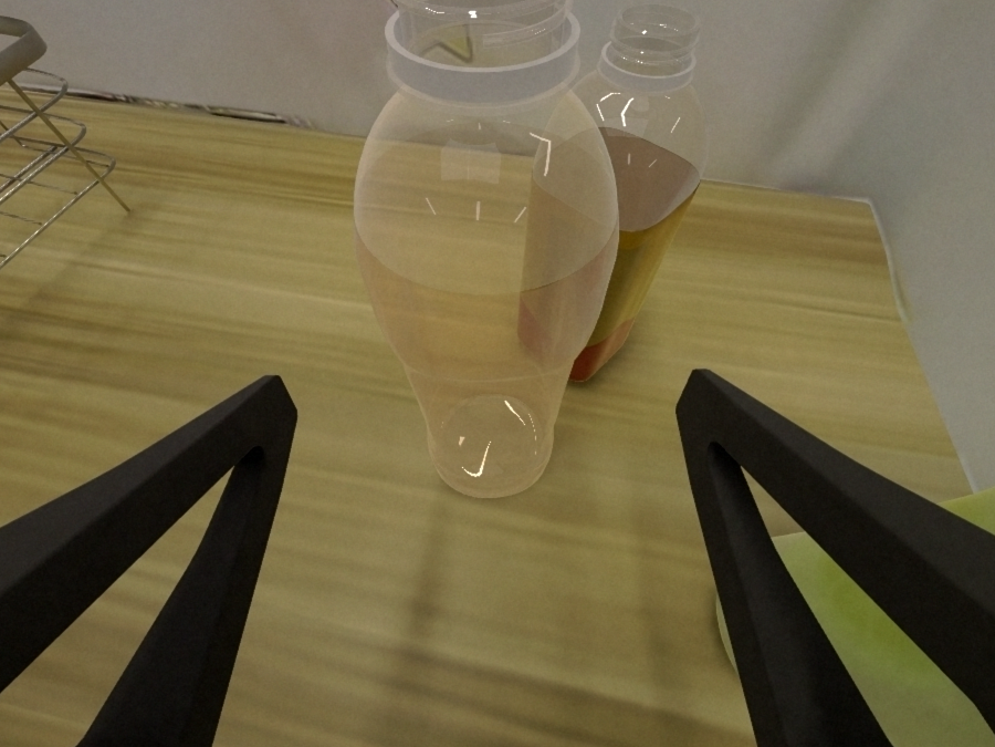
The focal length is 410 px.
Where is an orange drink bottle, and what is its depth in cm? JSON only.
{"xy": [437, 204], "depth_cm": 6.9}
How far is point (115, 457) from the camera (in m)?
0.225
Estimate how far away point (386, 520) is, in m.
0.208
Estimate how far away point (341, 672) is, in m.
0.175
